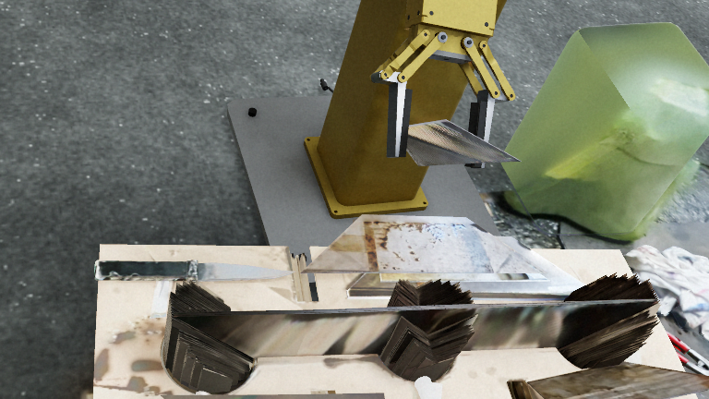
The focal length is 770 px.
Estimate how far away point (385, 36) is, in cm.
114.7
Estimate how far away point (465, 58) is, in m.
0.775
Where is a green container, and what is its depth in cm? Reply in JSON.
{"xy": [600, 98], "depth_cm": 132.5}
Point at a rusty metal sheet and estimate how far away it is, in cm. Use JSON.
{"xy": [422, 246], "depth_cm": 89.4}
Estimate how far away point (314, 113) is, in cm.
154.5
